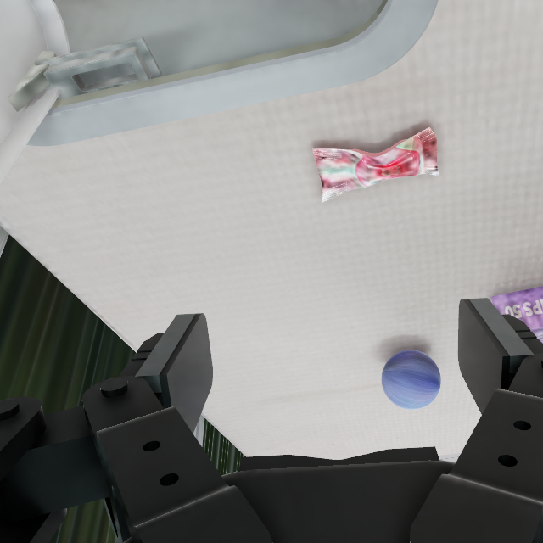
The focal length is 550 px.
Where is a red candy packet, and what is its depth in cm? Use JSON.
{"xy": [366, 170], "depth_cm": 37.7}
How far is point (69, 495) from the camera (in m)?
0.103
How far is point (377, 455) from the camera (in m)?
0.087
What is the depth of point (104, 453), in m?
0.081
